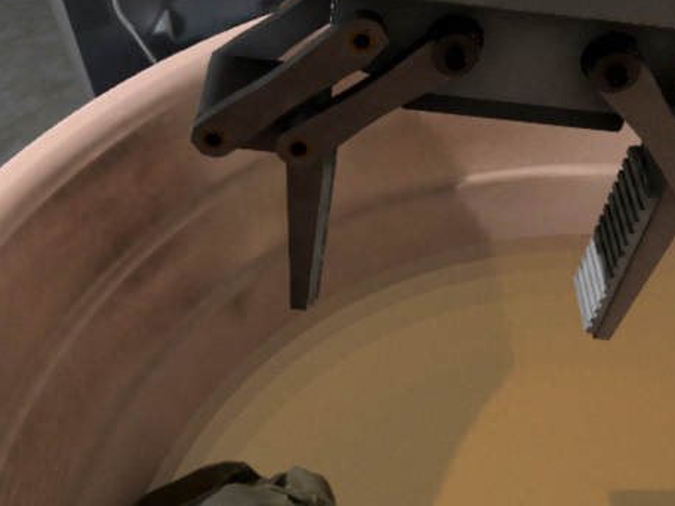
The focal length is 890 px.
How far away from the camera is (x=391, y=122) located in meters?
0.359

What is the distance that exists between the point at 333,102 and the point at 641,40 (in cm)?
6.8

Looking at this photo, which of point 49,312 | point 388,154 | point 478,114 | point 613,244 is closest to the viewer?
point 478,114

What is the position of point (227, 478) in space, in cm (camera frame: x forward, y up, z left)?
(30.3, -7.6, 3.7)

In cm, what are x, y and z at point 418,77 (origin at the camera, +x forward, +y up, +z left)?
(19.6, 3.9, -1.8)

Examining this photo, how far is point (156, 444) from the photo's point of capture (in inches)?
12.58

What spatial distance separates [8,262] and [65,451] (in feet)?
0.206

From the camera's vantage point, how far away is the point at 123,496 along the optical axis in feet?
0.988

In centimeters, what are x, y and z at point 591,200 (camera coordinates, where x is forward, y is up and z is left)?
(38.1, 2.2, -10.8)

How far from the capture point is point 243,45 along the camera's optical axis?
22.5cm

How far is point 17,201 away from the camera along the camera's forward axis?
0.267 metres

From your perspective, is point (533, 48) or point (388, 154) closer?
point (533, 48)

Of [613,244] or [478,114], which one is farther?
[613,244]

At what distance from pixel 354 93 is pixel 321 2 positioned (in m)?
0.031

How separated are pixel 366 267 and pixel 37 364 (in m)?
0.153

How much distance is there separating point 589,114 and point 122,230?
166 millimetres

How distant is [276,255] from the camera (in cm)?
35.6

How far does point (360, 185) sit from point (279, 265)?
47 mm

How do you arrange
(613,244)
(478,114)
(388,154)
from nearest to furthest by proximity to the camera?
(478,114)
(613,244)
(388,154)

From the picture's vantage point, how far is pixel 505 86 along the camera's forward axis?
20.2 cm

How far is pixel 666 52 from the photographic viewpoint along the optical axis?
7.66 inches

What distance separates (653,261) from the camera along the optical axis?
0.239 meters

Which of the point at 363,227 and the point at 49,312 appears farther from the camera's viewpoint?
the point at 363,227
